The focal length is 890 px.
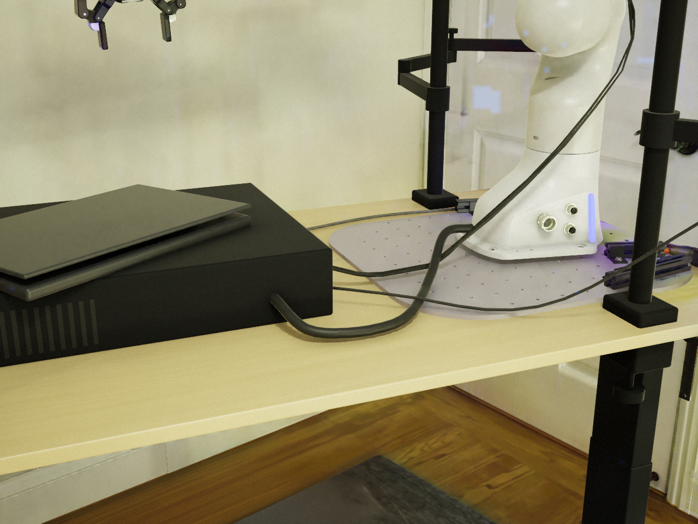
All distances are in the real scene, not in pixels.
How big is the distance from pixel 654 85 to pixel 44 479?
5.484ft

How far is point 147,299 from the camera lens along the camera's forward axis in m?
1.029

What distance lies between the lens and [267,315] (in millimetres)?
1094

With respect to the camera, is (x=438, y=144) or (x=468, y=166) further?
(x=468, y=166)

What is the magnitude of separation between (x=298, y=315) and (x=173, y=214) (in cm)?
20.7

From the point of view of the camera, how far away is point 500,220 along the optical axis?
1.296 m

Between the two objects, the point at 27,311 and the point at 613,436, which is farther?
the point at 613,436

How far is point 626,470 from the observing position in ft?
4.411

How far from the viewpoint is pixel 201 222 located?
1112 millimetres

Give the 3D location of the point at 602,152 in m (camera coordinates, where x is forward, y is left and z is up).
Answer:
(2.141, -0.608, 0.262)

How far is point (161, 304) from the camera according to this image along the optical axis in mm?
1037

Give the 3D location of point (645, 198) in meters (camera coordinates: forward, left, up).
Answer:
(1.076, -0.357, 0.076)

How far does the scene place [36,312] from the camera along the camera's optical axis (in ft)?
3.229

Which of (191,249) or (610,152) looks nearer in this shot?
(191,249)

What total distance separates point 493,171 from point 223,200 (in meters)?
1.360

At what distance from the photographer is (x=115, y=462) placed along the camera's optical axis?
2.214m

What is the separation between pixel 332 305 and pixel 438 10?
2.063ft
